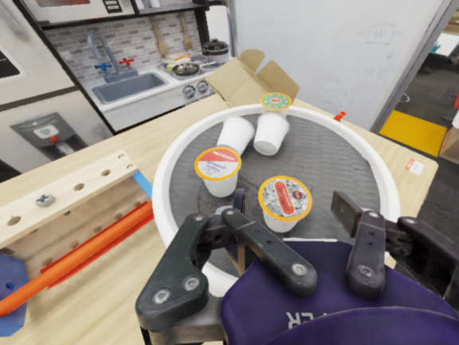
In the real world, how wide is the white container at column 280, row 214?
4.8 cm
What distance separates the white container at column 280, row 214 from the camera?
15.8 cm
